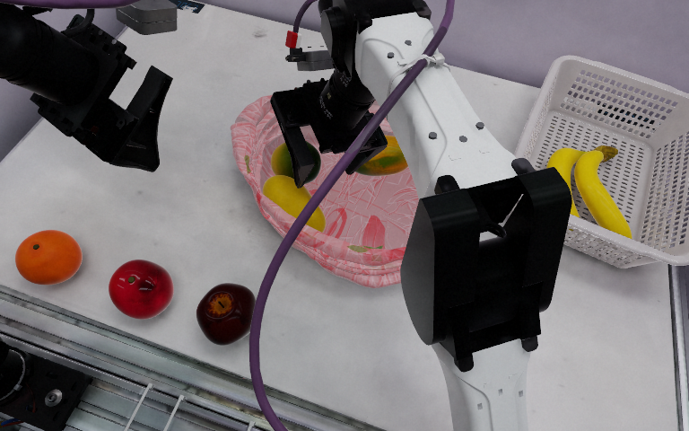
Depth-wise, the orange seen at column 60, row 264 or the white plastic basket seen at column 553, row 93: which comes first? orange
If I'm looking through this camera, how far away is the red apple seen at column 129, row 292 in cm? 55.6
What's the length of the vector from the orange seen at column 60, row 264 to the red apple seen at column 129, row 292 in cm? 12.4
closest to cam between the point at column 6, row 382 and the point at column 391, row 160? point at column 6, row 382
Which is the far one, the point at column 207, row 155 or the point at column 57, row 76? point at column 207, row 155
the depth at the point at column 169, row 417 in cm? 55.3
